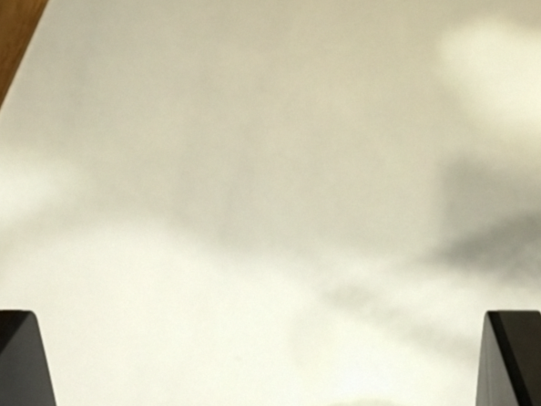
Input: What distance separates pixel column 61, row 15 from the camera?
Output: The camera is 0.217 metres from pixel column 61, row 15.
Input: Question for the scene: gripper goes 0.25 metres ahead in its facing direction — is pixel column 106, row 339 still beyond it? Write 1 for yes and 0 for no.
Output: 0
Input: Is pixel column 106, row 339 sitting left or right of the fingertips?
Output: The answer is left.
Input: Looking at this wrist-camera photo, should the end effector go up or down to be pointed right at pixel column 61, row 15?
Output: The answer is up.
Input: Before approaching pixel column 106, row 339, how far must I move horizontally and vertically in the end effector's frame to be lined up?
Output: Shift 0.071 metres left and 0.086 metres down.
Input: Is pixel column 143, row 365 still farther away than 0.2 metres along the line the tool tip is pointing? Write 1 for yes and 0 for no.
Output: 0
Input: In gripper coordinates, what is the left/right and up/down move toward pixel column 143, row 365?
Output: Shift 0.058 metres left and 0.095 metres down.
